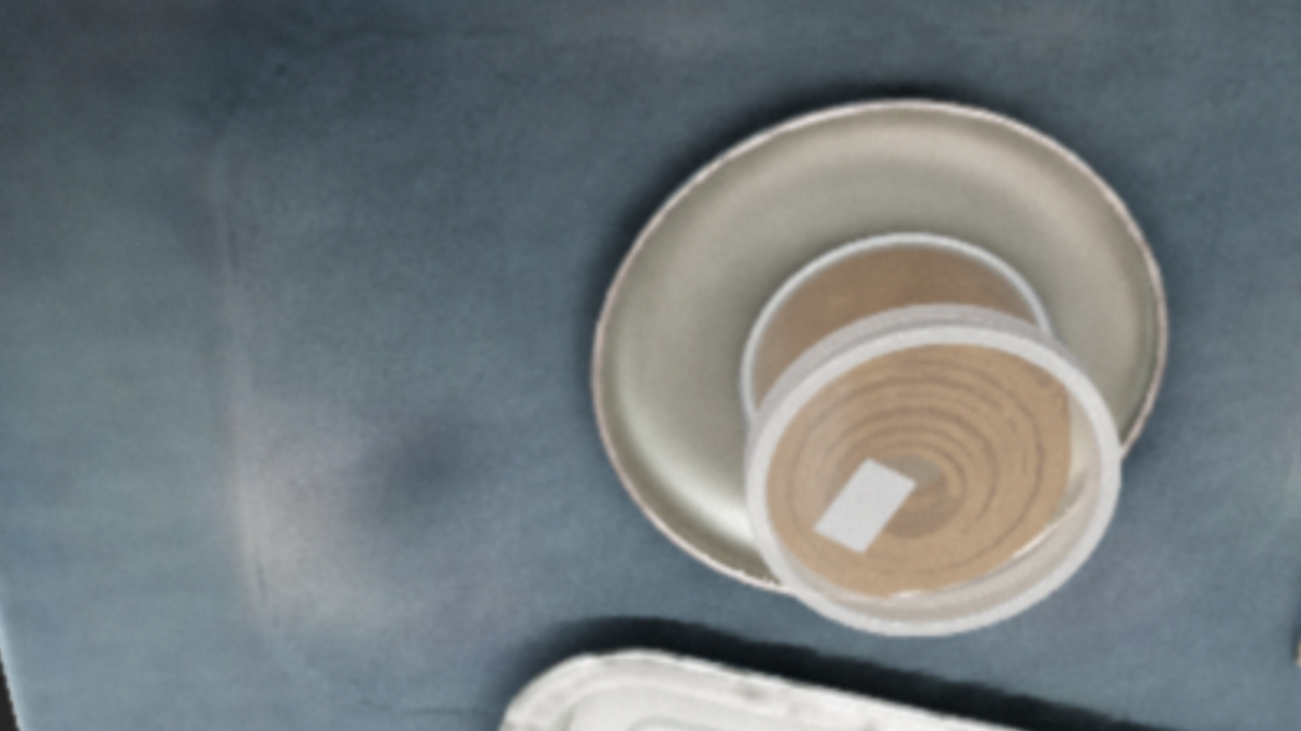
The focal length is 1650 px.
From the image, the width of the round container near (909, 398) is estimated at 7.8 centimetres.
